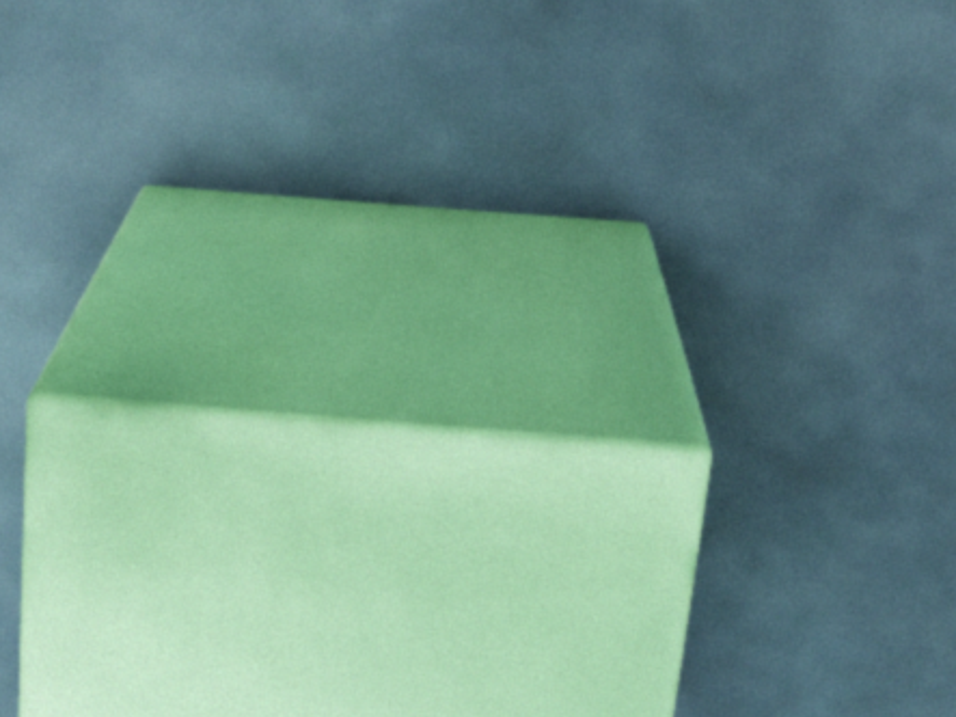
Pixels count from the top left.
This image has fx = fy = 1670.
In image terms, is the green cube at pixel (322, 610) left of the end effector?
Yes
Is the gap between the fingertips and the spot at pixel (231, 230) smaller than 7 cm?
No
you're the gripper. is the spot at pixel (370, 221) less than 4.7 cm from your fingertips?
No
